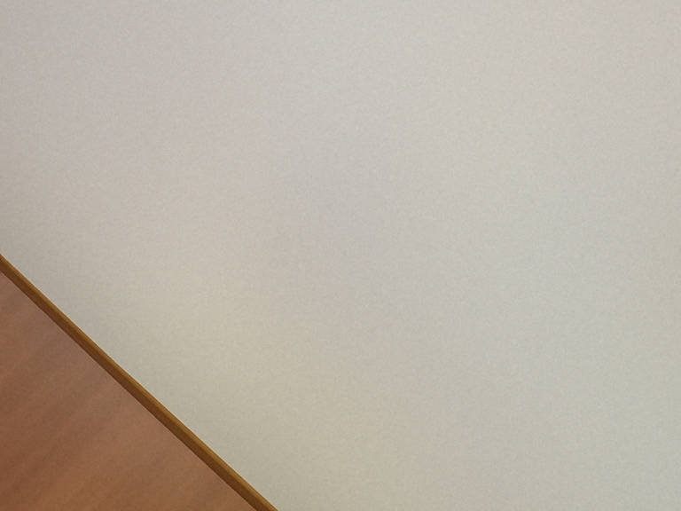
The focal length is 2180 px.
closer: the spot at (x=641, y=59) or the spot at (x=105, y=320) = The spot at (x=641, y=59).
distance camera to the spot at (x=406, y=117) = 0.41 metres.
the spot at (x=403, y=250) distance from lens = 0.44 metres.
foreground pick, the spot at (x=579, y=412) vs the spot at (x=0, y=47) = The spot at (x=579, y=412).
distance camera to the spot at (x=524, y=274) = 0.41 metres.
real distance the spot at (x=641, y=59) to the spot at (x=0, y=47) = 0.23 metres.
